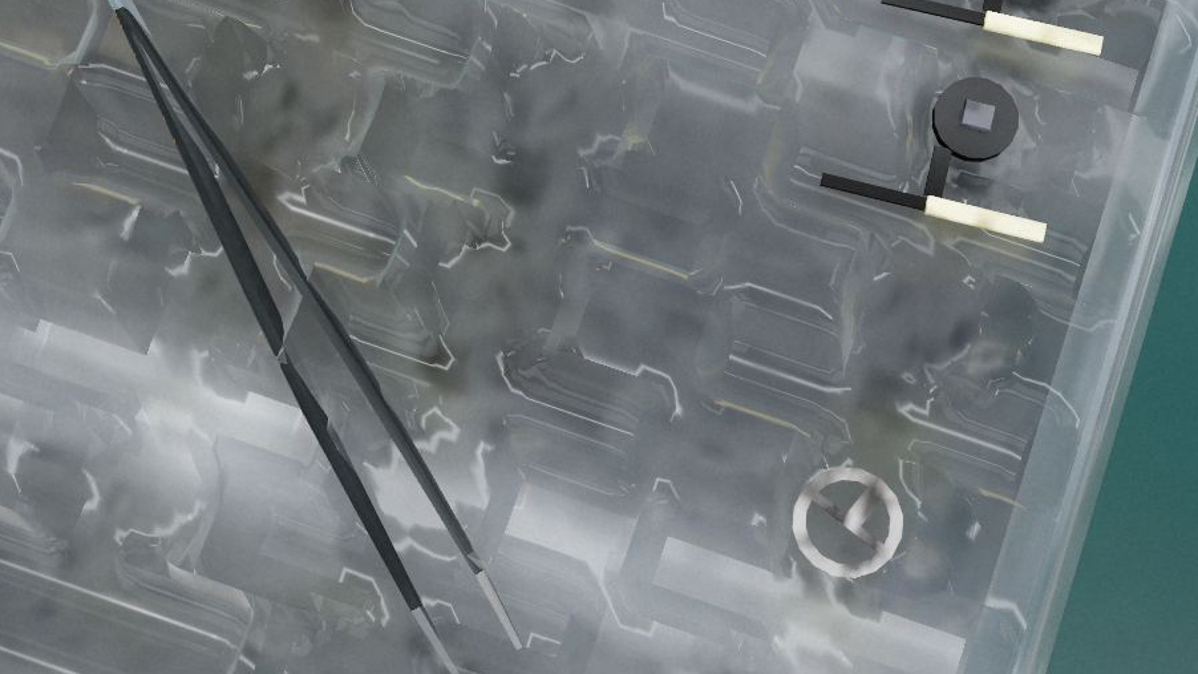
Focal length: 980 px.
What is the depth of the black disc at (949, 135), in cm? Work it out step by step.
Actual span ≈ 2.4 cm
Edge pixels: (930, 215), (964, 78)
Apparent span = √((964 − 930)² + (215 − 78)²) = 141 px
Depth = focal length × actual span ÷ apparent span = 980 × 2.4 ÷ 141 = 16.7 cm
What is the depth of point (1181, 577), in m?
0.158
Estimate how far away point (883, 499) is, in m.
0.153
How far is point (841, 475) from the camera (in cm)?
15.3
